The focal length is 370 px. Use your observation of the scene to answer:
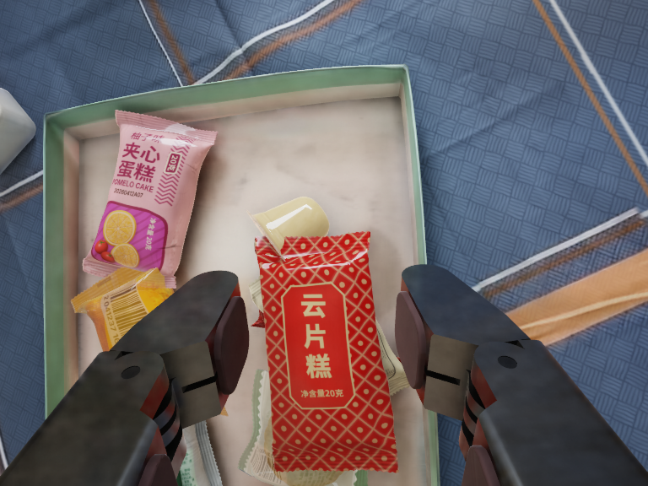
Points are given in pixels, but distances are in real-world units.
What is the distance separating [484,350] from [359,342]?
0.080m

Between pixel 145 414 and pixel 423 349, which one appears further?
pixel 423 349

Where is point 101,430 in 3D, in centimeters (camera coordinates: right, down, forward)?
(-5.2, 4.4, 8.8)

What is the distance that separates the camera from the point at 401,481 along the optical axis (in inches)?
8.64

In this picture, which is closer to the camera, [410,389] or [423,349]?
[423,349]

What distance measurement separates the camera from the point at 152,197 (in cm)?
22.3

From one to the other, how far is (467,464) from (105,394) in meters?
0.093

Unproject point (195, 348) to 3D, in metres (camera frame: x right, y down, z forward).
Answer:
(-0.041, 0.033, 0.118)

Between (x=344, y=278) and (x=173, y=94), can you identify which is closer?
(x=344, y=278)

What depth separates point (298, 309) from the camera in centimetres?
18.6

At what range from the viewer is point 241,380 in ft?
0.787

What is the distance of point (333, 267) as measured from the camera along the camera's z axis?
0.185 metres

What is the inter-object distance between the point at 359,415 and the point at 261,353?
8.2cm

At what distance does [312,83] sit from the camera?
0.222 metres

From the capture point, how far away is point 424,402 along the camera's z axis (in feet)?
0.430

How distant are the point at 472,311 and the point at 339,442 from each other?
101 mm

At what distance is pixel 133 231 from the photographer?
222 millimetres
